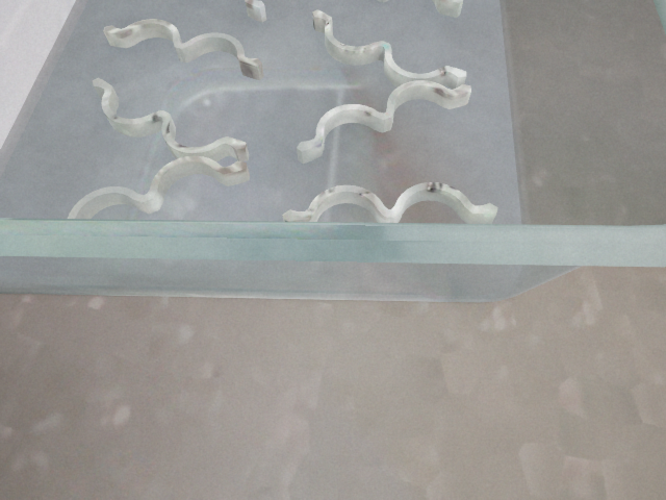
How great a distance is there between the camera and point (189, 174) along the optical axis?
0.20 metres

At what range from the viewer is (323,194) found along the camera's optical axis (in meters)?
0.19

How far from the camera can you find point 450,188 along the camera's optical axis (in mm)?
189

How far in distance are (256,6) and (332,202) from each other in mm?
111

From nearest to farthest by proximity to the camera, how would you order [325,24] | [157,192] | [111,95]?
[157,192] < [111,95] < [325,24]

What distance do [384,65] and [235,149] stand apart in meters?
0.08

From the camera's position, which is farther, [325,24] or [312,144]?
[325,24]

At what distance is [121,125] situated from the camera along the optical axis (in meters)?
0.21

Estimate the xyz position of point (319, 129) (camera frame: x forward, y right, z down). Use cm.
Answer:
(20.4, -0.5, -4.8)

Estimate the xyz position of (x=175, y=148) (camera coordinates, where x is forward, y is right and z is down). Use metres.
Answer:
(0.201, -0.062, -0.040)

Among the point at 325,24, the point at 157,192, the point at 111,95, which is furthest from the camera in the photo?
the point at 325,24

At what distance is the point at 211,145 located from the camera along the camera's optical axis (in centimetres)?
20.1

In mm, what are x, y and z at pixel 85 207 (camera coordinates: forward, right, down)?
(190, -92, -16)

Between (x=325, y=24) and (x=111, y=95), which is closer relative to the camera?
(x=111, y=95)

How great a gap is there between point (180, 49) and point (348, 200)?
0.350ft

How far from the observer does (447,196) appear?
0.19 metres

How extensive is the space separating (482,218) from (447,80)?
0.07 metres

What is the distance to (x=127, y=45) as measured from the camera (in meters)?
0.24

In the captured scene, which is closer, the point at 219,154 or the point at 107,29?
the point at 219,154

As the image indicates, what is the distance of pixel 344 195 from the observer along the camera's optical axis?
19.2cm

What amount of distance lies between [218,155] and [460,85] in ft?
0.34

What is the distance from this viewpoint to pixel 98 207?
19.5cm
